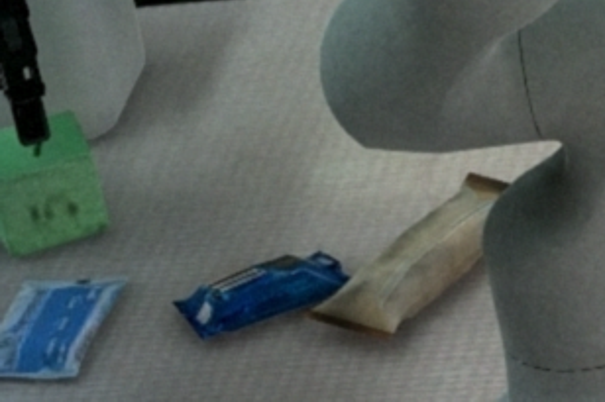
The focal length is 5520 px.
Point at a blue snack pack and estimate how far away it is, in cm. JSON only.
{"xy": [285, 283], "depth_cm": 372.1}
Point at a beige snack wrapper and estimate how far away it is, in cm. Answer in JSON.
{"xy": [382, 283], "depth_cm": 369.5}
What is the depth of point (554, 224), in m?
3.283
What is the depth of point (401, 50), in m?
3.208
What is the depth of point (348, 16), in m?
3.253
